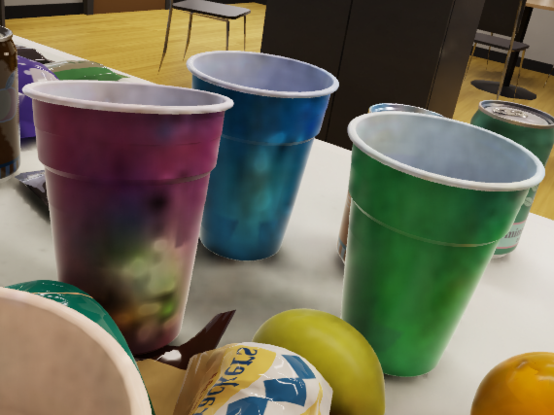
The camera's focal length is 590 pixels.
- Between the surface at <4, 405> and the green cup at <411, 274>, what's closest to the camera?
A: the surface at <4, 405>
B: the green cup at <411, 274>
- A
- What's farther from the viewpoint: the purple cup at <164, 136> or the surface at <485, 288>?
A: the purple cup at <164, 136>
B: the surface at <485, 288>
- B
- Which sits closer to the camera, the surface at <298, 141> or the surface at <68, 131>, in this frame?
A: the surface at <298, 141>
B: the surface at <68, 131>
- B
